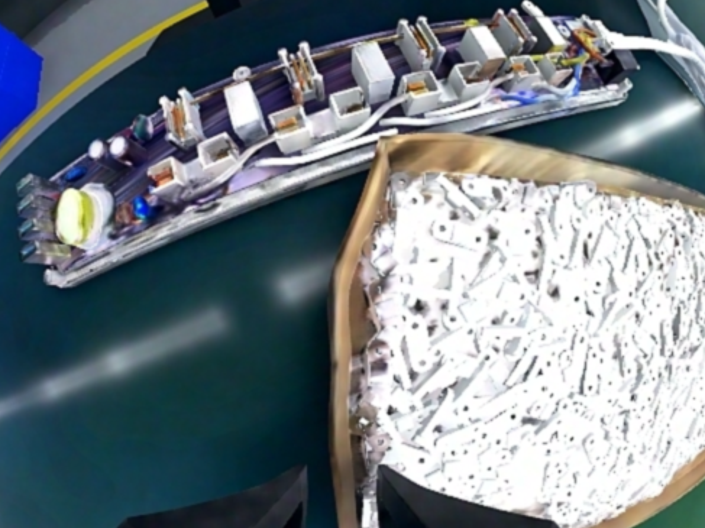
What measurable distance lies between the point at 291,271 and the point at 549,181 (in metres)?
0.114

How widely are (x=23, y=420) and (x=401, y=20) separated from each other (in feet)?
1.056

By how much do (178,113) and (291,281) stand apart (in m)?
0.084

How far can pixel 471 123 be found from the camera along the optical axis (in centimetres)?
12.9

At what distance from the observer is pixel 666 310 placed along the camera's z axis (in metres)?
0.115

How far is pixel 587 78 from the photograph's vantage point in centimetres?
12.5

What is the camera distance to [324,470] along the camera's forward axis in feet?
0.427

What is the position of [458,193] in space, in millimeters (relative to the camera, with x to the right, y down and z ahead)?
(37, -25, 109)

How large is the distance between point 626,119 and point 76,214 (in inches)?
11.68

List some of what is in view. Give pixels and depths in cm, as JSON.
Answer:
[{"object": "white clip", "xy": [456, 233], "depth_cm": 10.8}, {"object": "shallow open-top box", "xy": [407, 152], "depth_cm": 10.4}, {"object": "long narrow electronic strip", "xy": [342, 103], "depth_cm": 11.3}, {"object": "white cord", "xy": [624, 44], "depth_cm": 11.9}]

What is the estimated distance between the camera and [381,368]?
0.106 metres

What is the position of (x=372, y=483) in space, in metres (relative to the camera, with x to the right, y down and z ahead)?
(0.008, 0.083, 0.105)

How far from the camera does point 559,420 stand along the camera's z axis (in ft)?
0.358

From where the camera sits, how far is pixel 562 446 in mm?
109

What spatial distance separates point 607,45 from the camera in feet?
0.388
